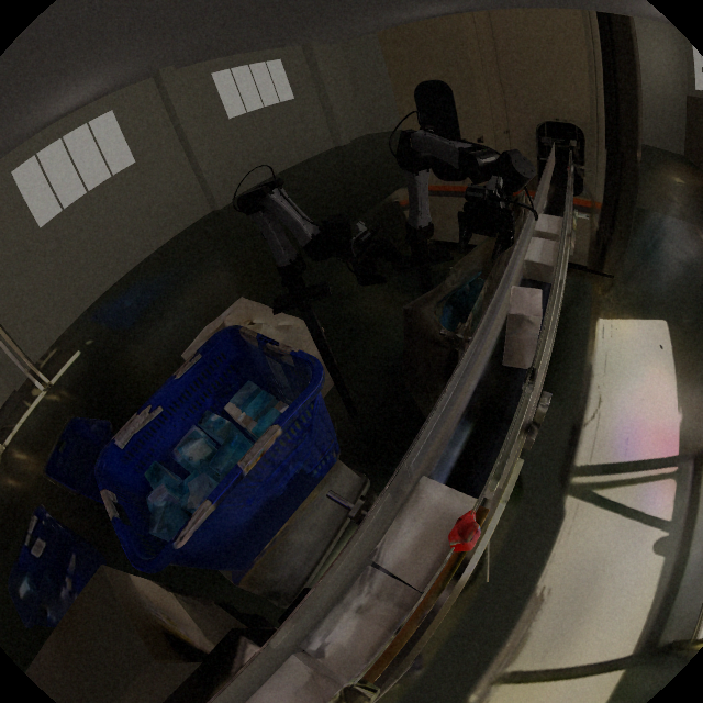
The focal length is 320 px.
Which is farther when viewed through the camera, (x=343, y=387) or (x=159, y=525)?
(x=343, y=387)

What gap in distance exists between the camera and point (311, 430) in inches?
32.10

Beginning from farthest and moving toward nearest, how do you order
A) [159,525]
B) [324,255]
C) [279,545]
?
[279,545]
[324,255]
[159,525]

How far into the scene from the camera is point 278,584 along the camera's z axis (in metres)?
0.909

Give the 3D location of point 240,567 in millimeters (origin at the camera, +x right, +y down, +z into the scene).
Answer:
(-343, 664, 773)

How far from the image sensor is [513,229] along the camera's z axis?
49.9cm

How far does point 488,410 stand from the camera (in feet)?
1.717

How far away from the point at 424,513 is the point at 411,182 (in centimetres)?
81.5

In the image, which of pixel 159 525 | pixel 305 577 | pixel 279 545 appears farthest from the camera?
pixel 305 577

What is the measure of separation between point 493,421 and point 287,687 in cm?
52.8

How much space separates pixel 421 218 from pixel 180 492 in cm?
115.2

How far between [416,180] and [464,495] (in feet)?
2.556

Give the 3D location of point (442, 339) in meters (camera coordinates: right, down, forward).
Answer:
(0.180, -0.023, 0.611)

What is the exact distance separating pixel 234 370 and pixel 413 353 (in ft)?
2.078

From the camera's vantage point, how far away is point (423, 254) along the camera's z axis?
1003mm

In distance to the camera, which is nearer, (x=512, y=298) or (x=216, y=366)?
(x=512, y=298)

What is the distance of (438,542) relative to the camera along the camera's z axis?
1.133ft

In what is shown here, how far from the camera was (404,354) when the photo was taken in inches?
37.48

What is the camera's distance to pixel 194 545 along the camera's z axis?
1.916ft

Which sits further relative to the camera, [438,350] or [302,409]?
[302,409]

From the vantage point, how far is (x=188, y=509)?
766 millimetres

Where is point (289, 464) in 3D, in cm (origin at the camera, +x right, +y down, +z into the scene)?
(-16.3, 29.6, 78.6)

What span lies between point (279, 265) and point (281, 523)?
81.7 cm
